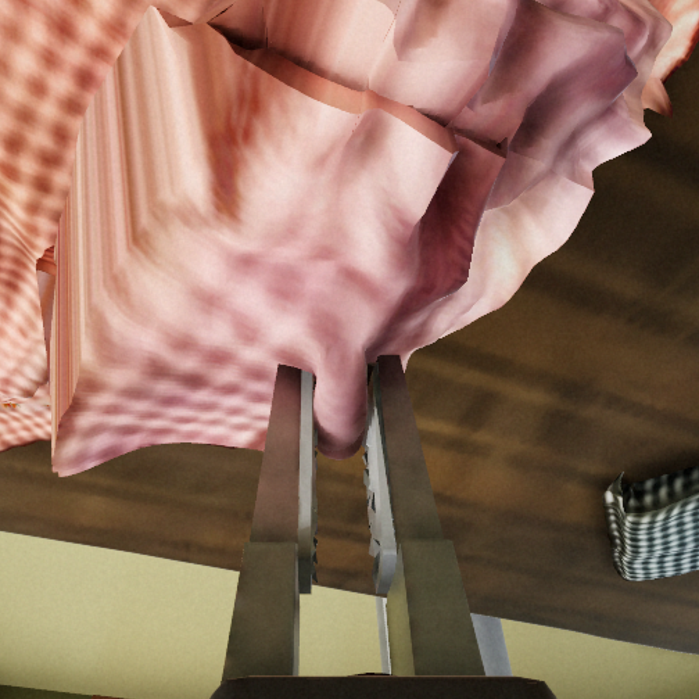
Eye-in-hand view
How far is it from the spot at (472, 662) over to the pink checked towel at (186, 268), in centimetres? 7.2 cm
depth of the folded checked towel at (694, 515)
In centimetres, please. 37.6 cm
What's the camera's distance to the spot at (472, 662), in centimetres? 7.1 cm
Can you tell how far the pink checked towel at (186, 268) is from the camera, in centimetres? 9.7 cm
